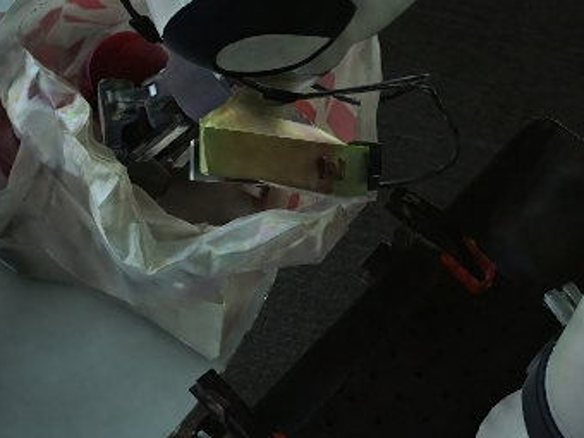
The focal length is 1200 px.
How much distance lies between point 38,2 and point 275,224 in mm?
227

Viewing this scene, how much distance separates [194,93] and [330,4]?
17.0 centimetres

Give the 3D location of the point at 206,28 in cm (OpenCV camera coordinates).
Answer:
(-4.4, -9.9, 62.1)

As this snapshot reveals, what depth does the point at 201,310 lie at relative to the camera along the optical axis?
0.858 meters

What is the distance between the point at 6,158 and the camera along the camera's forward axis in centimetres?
89.2

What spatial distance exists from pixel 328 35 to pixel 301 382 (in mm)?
328

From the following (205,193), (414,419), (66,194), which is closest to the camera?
(66,194)

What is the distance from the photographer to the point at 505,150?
102.7 centimetres

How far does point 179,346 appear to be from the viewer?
908 millimetres

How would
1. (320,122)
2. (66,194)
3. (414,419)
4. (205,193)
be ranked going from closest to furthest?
(66,194) → (414,419) → (320,122) → (205,193)

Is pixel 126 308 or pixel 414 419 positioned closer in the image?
pixel 414 419

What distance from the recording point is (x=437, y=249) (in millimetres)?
967

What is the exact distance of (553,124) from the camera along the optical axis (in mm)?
1046

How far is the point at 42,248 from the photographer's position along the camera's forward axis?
876 millimetres

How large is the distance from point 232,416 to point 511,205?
0.318 metres

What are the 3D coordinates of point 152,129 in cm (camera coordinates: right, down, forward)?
(-10.0, -6.4, 85.6)

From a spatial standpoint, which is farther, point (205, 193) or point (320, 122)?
point (205, 193)

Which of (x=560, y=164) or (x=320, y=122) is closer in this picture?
(x=320, y=122)

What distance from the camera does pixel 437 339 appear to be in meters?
0.898

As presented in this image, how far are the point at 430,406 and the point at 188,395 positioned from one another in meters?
0.179

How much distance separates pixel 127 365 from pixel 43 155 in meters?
0.186

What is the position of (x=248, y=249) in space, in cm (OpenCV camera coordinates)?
(-2.8, 2.0, 76.8)

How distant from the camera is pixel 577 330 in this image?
0.653 metres
